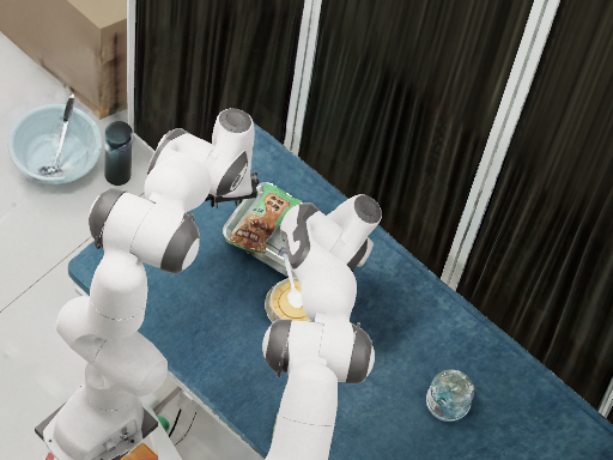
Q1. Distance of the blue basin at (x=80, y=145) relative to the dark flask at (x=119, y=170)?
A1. 0.18 m.

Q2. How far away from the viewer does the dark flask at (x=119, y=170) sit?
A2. 5.32 m.

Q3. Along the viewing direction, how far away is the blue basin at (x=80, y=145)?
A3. 5.44 m.

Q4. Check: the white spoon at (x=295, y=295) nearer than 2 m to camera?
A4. No.

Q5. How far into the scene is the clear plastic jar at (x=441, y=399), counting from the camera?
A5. 4.29 m.

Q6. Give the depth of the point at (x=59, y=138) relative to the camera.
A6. 5.45 m.

